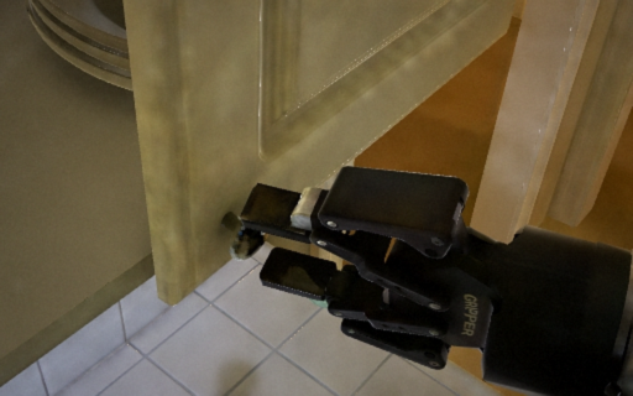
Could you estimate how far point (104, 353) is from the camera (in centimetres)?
95.4

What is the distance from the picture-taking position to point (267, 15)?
14.62 inches

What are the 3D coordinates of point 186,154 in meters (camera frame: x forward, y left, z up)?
(0.361, 0.059, 0.020)

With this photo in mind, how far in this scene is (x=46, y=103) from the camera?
0.519m

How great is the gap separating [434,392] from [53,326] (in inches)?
25.28

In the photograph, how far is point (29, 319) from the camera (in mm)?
392

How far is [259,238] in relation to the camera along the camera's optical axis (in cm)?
40.5

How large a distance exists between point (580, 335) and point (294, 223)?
0.131 m

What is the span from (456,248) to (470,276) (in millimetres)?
14

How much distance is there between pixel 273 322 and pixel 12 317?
0.638 m

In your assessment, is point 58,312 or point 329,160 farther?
point 329,160

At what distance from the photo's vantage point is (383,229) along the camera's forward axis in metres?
0.330

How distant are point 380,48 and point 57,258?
219 mm

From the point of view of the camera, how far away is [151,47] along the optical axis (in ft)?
1.040

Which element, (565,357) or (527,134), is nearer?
(565,357)

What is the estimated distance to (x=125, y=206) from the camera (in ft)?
1.493

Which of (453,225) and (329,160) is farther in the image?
(329,160)

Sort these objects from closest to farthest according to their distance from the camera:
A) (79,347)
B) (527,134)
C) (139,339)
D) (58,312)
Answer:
1. (58,312)
2. (79,347)
3. (139,339)
4. (527,134)

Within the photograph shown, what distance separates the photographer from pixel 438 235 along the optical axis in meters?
0.318

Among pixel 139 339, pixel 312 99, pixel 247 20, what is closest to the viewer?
pixel 247 20

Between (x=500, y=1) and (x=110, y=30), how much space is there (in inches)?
11.05

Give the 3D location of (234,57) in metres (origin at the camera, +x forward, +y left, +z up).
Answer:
(0.354, 0.036, 0.062)

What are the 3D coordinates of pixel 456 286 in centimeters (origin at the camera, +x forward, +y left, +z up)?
(35.1, -6.2, -3.9)
